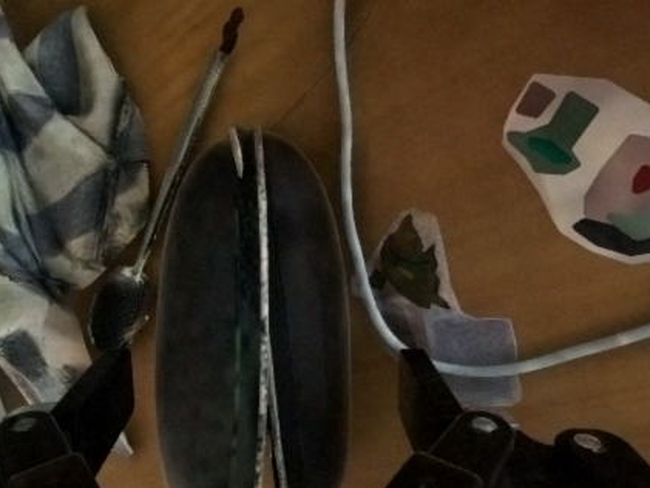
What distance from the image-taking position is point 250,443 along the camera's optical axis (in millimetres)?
132

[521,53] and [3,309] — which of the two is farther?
[3,309]

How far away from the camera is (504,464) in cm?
9.6

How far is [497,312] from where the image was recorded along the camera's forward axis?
168mm

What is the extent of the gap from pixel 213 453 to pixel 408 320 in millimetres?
84

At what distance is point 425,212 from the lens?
0.560ft

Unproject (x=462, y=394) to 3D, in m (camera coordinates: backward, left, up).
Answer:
(-0.179, -0.049, -0.054)

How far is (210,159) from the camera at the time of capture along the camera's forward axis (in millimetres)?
142

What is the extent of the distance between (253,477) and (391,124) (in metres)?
0.121

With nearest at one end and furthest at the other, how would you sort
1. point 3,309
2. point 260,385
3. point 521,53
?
1. point 260,385
2. point 521,53
3. point 3,309

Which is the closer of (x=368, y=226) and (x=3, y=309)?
(x=368, y=226)

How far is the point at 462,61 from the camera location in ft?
0.512

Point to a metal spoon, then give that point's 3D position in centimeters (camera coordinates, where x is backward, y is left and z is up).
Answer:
[111, 305], at (-24.5, 11.2, -3.2)

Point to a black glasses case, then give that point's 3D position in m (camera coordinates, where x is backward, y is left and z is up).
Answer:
(215,318), at (-0.127, 0.030, -0.020)

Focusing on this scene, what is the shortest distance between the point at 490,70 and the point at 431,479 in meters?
0.123

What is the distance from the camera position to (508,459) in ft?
0.332

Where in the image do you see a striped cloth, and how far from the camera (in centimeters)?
(6, 152), 21.7 centimeters

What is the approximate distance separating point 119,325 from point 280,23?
167 millimetres

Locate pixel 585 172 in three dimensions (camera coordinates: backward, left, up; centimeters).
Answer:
(-14.8, -7.7, 2.1)

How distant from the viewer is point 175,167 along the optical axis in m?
0.208
